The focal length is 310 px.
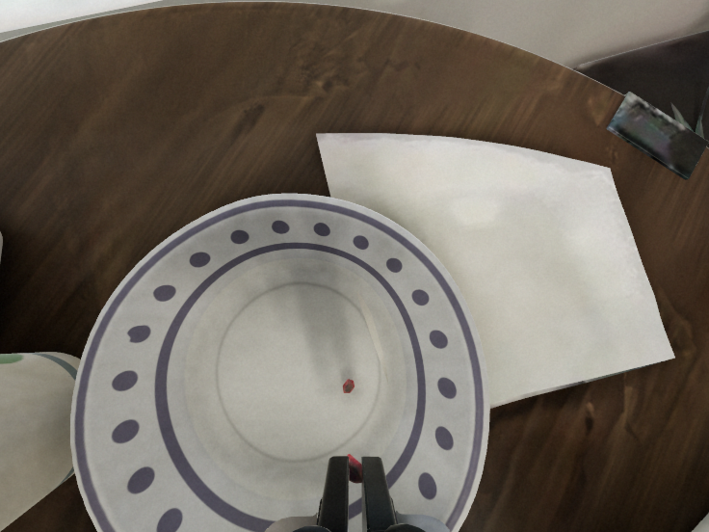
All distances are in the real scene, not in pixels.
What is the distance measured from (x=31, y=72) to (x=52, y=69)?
11 mm

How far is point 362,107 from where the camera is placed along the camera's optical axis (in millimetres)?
168

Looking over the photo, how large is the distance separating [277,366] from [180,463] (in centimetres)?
5.2

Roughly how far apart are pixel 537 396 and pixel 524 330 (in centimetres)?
3.4

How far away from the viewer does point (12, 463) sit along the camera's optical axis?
96mm

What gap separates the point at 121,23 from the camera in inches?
6.66

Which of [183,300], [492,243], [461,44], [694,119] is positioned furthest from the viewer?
[694,119]

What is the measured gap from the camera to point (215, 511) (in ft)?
0.39

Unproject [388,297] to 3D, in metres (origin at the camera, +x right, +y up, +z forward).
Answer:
(0.016, -0.014, 0.141)

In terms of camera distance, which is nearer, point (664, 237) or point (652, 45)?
point (664, 237)

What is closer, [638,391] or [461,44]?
[638,391]

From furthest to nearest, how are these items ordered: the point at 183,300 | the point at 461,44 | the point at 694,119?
1. the point at 694,119
2. the point at 461,44
3. the point at 183,300

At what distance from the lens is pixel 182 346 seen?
13.7cm

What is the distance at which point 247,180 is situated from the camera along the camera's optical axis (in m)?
0.16

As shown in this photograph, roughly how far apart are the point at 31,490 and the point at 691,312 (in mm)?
296

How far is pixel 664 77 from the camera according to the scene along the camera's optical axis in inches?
27.86

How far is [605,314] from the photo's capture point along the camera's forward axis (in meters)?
0.15

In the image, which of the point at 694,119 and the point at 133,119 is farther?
the point at 694,119

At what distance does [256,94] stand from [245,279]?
102 millimetres

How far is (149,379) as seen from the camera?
124 millimetres

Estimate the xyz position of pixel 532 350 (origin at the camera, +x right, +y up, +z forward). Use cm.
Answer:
(8.5, -4.0, 14.7)

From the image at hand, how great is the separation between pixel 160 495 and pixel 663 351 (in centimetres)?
22.0

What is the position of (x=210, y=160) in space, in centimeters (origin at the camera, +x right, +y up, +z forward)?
(-7.6, 5.6, 16.1)
